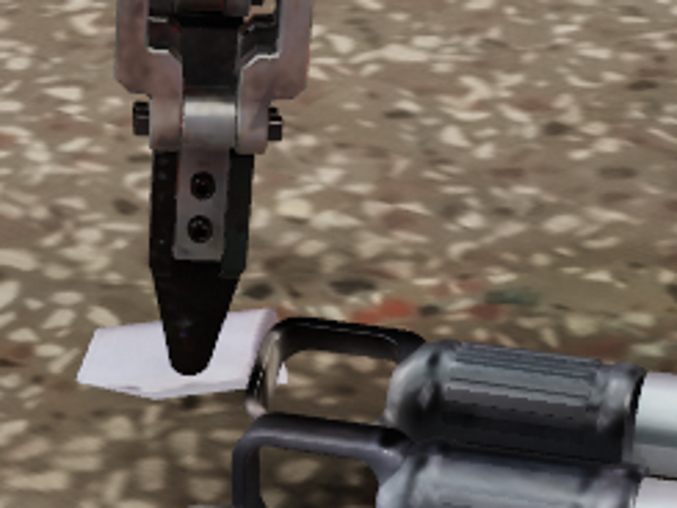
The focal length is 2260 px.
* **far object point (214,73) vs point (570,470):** Point (214,73).
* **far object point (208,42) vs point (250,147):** Point (208,42).
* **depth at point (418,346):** 0.476 m.
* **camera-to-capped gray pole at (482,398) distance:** 0.457 m.
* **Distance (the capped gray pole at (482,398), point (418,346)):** 0.025 m.
